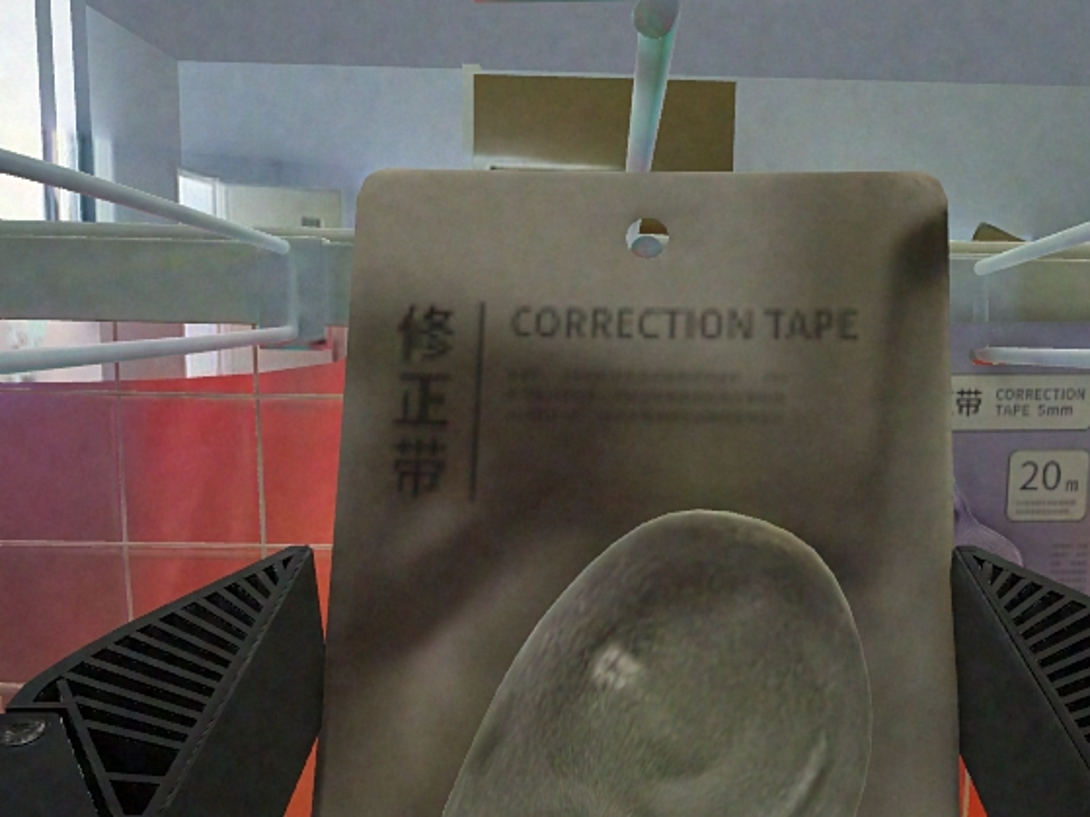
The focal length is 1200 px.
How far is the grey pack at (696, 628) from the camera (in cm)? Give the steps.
Physical span ≈ 9.2 cm
Opposite edges: (325, 630), (953, 627)
Span in the image = sqrt((953 - 325)^2 + (630 - 627)^2) = 628 px
Distance = focal length * physical span / span in the image = 1200 * 9.2 / 628 = 17.6 cm
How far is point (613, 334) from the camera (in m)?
0.186
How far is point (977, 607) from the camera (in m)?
0.161
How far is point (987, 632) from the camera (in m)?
0.157
